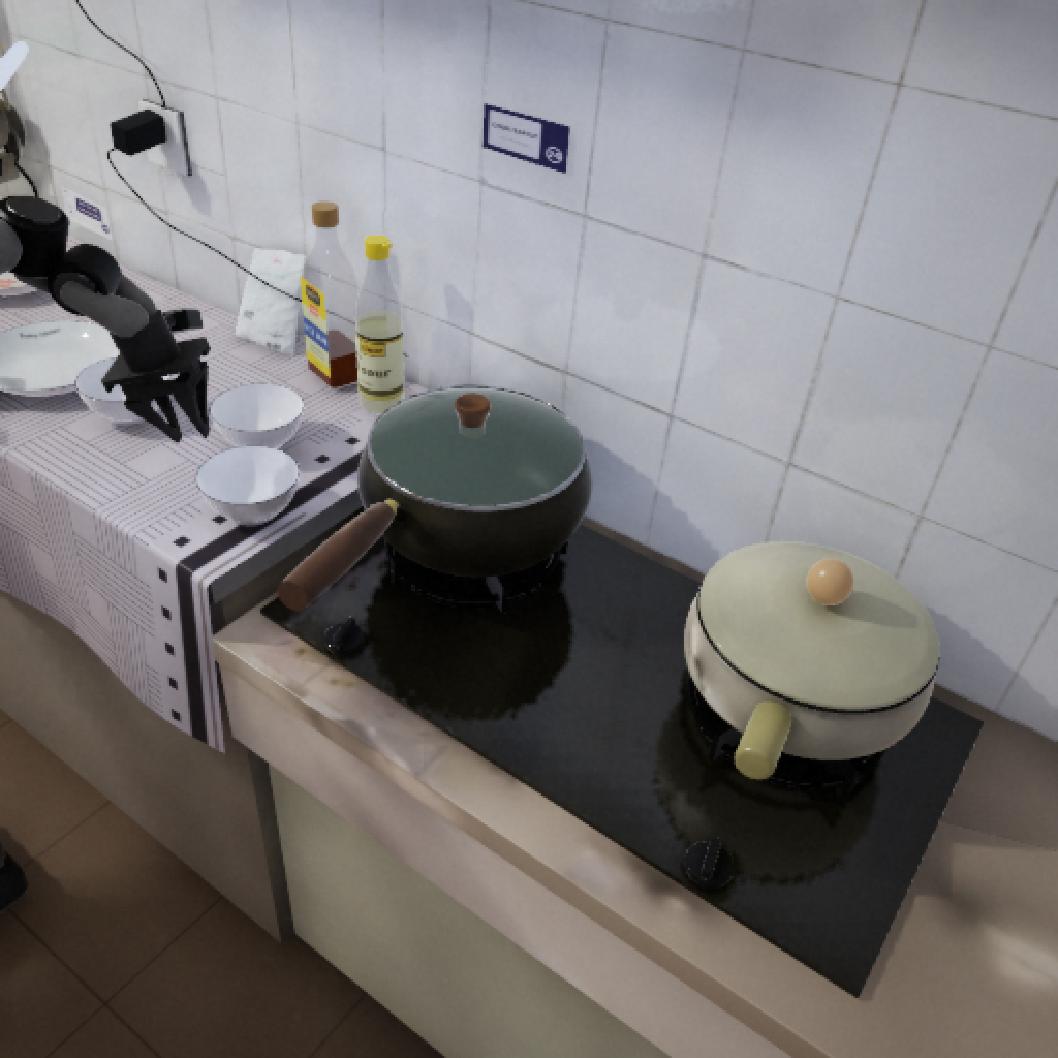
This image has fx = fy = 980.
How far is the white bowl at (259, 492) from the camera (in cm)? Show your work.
Actual size ≈ 11.8 cm
Opposite edges: (196, 486), (297, 486)
Apparent size = 297 − 196 = 101 px
Depth = focal length × actual size ÷ apparent size = 980 × 11.8 ÷ 101 = 114.5 cm
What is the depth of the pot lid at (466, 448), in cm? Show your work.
Actual size ≈ 24.8 cm
Opposite edges: (367, 448), (584, 448)
Apparent size = 584 − 367 = 217 px
Depth = focal length × actual size ÷ apparent size = 980 × 24.8 ÷ 217 = 112.0 cm
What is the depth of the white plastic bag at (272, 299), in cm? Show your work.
Actual size ≈ 14.0 cm
Opposite edges: (263, 345), (282, 250)
Apparent size = √((282 − 263)² + (345 − 250)²) = 97 px
Depth = focal length × actual size ÷ apparent size = 980 × 14.0 ÷ 97 = 141.4 cm
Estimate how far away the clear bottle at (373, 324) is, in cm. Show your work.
Actual size ≈ 6.0 cm
Opposite edges: (355, 325), (402, 323)
Apparent size = √((402 − 355)² + (325 − 323)²) = 47 px
Depth = focal length × actual size ÷ apparent size = 980 × 6.0 ÷ 47 = 125.1 cm
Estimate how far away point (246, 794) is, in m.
1.348
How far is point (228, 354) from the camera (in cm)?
144.4
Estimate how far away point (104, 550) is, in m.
1.167
